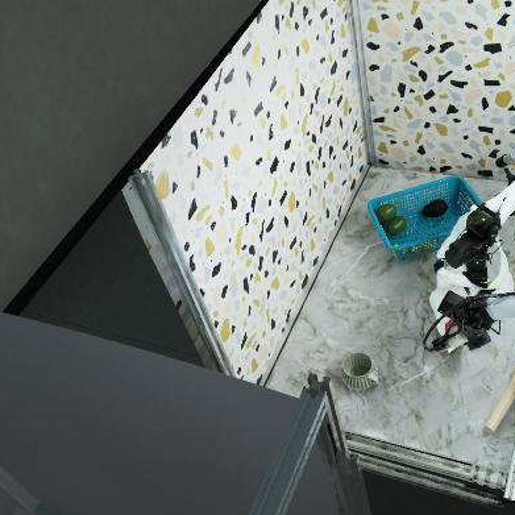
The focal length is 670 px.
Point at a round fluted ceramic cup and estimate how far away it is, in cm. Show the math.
Location: (356, 370)
Endpoints: (351, 354), (365, 388)
Apparent size = sqrt((365 - 351)^2 + (388 - 354)^2) = 37 px
True size: about 10.8 cm
Depth = focal length * true size / apparent size = 670 * 10.8 / 37 = 195.6 cm
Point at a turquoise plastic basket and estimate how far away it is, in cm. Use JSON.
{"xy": [426, 232], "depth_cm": 231.2}
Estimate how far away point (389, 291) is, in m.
2.167
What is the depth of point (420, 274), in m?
2.195
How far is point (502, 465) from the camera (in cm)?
171.5
